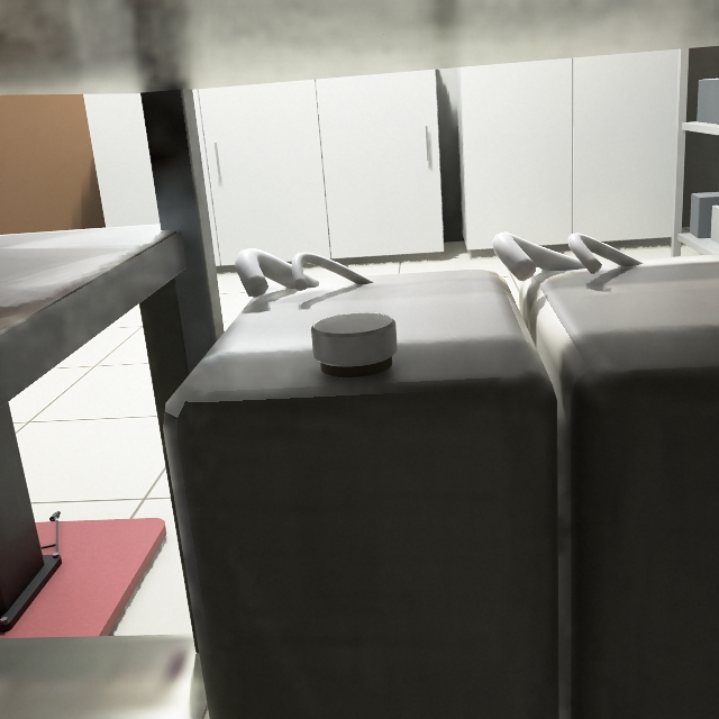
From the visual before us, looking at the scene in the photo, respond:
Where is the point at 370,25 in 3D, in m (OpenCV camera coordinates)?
(0.003, -0.083, 0.204)

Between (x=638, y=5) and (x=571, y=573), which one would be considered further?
(x=571, y=573)

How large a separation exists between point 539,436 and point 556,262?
315 mm

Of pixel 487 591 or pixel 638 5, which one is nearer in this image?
pixel 638 5

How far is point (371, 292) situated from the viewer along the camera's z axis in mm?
754

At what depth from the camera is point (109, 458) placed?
1.834 meters

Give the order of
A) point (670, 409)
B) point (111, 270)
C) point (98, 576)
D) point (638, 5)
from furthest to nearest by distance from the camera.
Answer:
point (98, 576), point (111, 270), point (670, 409), point (638, 5)

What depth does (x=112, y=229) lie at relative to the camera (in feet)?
2.433

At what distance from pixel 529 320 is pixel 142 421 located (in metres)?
1.489

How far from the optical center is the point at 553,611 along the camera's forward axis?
0.549 meters

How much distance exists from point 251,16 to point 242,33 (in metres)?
0.038

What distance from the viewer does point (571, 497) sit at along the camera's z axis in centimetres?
54.6

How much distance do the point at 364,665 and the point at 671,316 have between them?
1.085 feet

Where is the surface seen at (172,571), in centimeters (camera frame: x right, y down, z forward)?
(-30.9, 35.0, 136.6)

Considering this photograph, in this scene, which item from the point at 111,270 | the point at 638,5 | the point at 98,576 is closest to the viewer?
the point at 638,5

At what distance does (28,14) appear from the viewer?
0.131 m

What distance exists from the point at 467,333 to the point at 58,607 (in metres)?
0.916

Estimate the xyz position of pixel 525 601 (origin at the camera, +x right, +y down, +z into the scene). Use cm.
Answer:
(10.7, 15.6, 53.3)

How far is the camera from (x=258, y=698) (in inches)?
22.37

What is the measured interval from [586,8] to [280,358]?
0.400m

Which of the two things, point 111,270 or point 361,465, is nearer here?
point 361,465

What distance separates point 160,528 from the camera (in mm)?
1452

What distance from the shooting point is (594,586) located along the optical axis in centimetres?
53.6
